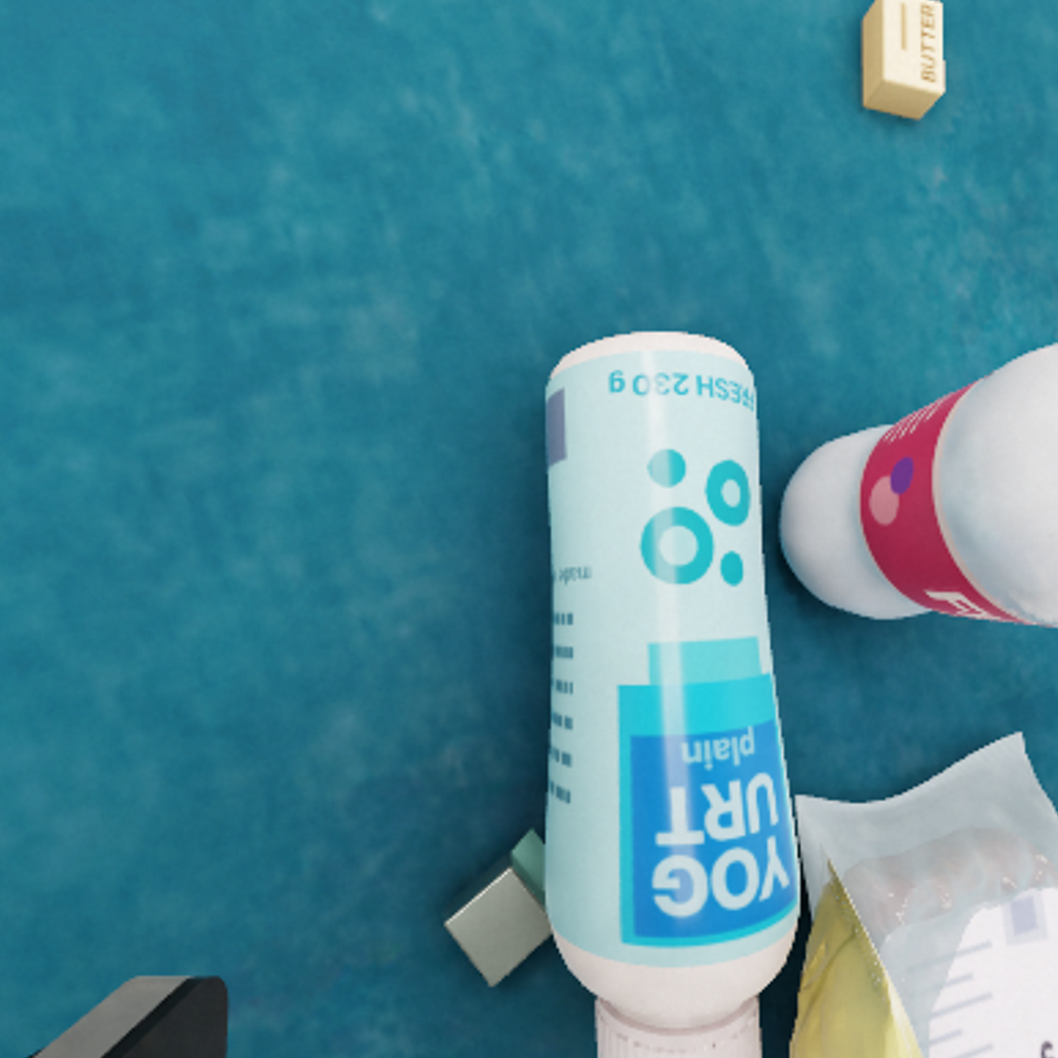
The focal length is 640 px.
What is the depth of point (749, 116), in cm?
24.1
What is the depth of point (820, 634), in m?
0.224
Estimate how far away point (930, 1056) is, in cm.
17.9
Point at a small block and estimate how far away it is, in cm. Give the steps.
Position in the image: (900, 39)
Endpoints: (863, 54), (942, 54)
Apparent size = 942 - 863 = 79 px
Actual size ≈ 2.9 cm
Distance from the camera = focal length · actual size / apparent size = 640 · 2.9 / 79 = 23.5 cm
